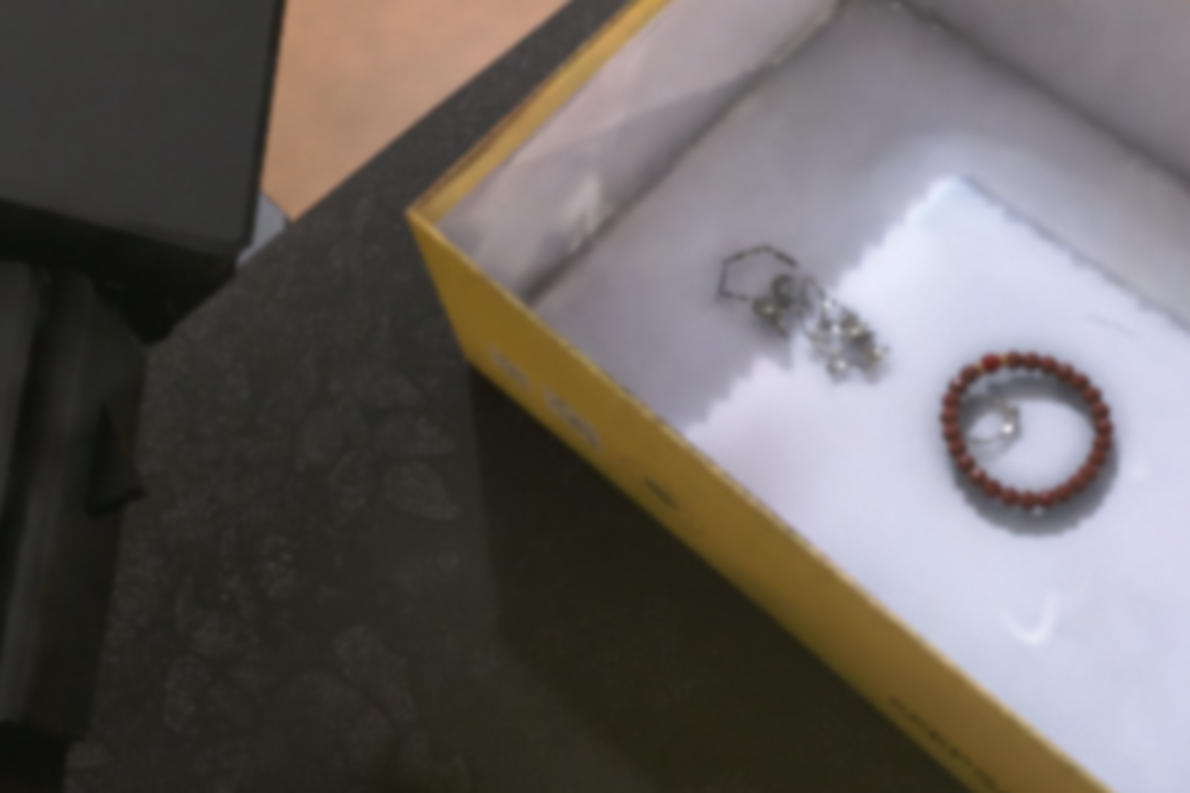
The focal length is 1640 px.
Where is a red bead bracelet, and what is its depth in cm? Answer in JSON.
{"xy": [1012, 359], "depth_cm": 60.2}
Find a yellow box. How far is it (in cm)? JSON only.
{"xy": [1150, 133], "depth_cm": 63.7}
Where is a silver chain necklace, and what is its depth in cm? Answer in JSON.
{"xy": [778, 309], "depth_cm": 61.9}
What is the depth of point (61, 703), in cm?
37.2
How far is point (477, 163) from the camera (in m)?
0.558
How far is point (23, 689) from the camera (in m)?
0.346
